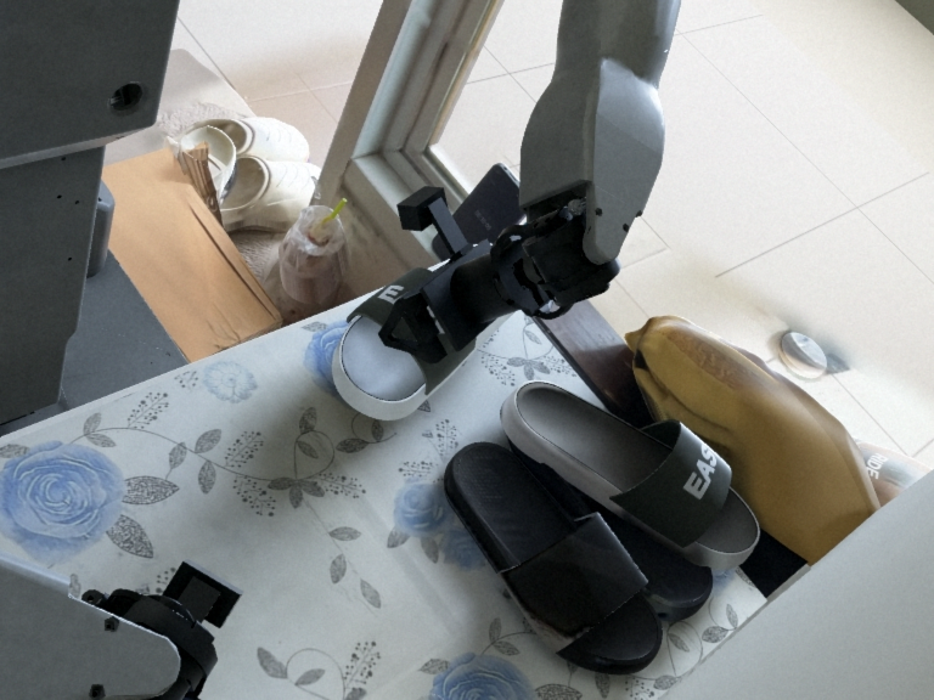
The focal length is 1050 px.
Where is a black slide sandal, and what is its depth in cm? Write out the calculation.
Location: (574, 598)
Endpoints: (474, 442), (638, 672)
Size in pixels = √((638 − 474)² + (672 − 442)²) = 282 px
Physical size ≈ 26.2 cm
Depth = focal length × physical size / size in pixels = 1050 × 26.2 / 282 = 97.6 cm
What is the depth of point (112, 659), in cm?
47.7
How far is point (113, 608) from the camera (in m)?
0.52
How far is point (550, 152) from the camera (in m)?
0.87
